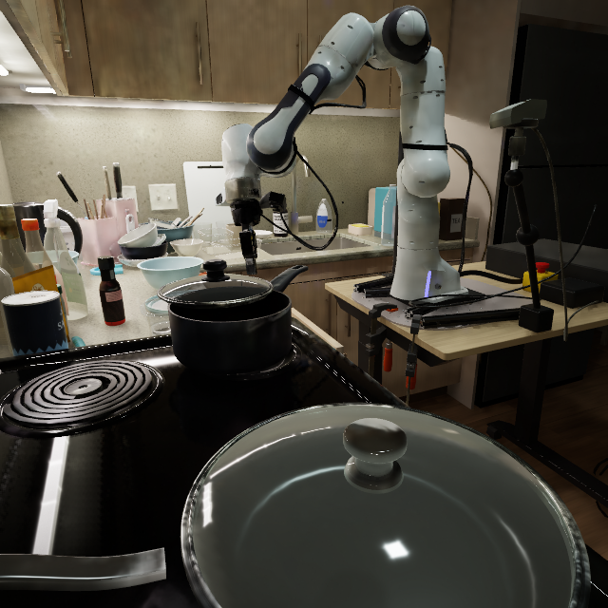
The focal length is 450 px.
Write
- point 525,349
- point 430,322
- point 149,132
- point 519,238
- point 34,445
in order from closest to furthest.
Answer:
1. point 34,445
2. point 519,238
3. point 430,322
4. point 525,349
5. point 149,132

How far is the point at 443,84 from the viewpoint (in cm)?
108.7

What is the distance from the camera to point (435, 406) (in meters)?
2.319

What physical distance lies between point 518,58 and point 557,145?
420 millimetres

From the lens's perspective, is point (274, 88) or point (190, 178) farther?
point (190, 178)

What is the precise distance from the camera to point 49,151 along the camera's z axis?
6.070ft

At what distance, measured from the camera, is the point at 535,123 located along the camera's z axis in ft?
2.335

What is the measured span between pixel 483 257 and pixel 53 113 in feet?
6.371

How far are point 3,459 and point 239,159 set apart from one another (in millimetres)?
780

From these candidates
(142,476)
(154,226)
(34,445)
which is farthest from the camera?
(154,226)

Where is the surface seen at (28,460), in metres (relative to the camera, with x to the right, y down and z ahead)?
(-0.299, 0.170, 0.485)

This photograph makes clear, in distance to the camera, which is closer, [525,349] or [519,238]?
[519,238]

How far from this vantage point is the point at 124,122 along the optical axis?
1928 mm

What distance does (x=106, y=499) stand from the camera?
16.79 inches

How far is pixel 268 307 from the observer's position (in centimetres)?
78.3

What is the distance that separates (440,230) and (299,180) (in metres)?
0.758

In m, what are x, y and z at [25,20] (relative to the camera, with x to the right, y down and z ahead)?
(-0.455, -0.463, 0.729)

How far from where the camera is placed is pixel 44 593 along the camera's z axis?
0.333 metres

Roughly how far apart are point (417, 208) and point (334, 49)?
441 mm

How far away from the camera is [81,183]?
192.7 centimetres

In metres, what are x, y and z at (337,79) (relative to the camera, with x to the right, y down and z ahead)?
(0.076, -0.509, 1.010)

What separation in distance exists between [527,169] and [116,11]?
172.1cm
